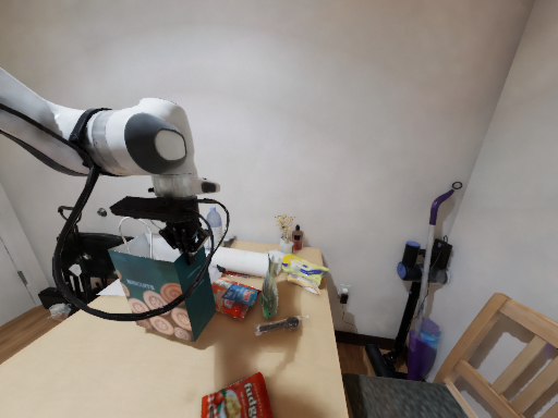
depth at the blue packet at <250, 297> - 65.9 centimeters
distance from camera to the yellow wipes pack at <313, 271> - 75.7 centimeters
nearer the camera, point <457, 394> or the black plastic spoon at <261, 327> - the black plastic spoon at <261, 327>
